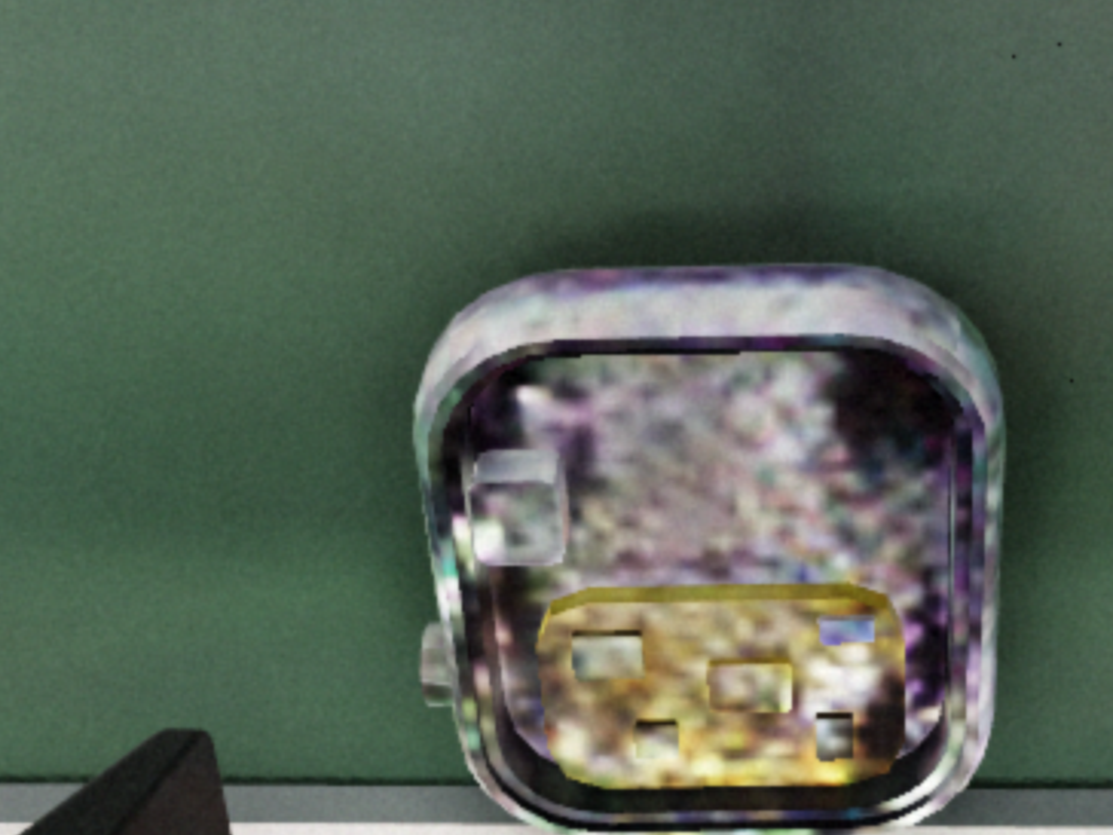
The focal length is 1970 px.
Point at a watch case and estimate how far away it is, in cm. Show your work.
Location: (610, 445)
Endpoints: (431, 558), (999, 547)
Size in the image = √((999 - 431)² + (558 - 547)²) = 568 px
True size ≈ 3.8 cm
Depth = focal length × true size / size in the image = 1970 × 3.8 / 568 = 13.2 cm
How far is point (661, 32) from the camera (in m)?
0.12
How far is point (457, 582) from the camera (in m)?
0.13
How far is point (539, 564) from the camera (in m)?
0.13
